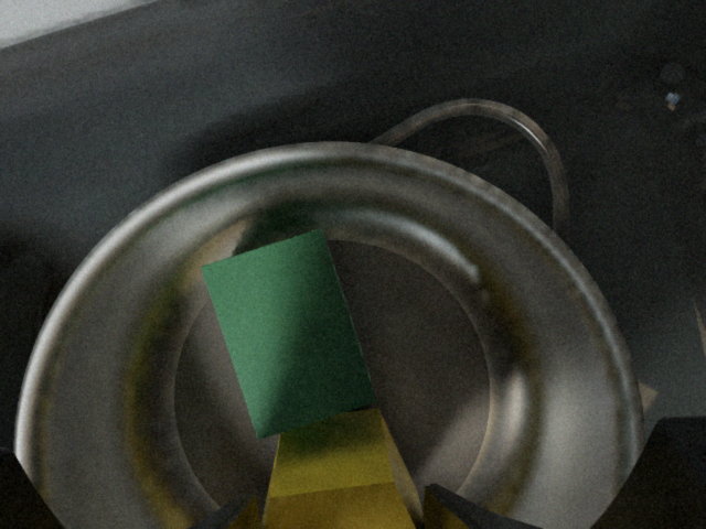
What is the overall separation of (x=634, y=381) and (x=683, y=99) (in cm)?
8.6

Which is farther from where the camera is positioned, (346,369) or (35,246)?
(35,246)

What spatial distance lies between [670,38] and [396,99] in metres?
0.07

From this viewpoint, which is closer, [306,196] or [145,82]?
[145,82]

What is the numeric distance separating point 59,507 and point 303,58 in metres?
0.10

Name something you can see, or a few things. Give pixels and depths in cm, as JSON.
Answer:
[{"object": "green block", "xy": [311, 378], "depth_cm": 14.4}]

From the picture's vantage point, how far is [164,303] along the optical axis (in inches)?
7.04

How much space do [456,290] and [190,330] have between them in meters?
0.07

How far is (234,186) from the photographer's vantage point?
0.444 feet

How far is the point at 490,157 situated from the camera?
0.18 m

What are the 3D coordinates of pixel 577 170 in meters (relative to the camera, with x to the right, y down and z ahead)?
(0.060, -0.025, 0.184)

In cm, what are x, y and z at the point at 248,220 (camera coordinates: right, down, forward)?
(-2.7, -1.1, 17.8)

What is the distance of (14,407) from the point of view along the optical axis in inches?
6.79

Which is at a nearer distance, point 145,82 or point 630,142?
point 145,82

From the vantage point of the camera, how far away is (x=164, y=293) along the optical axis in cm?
17.8

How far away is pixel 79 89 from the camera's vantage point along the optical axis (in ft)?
0.39

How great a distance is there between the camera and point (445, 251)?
181 mm

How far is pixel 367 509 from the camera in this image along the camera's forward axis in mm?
136
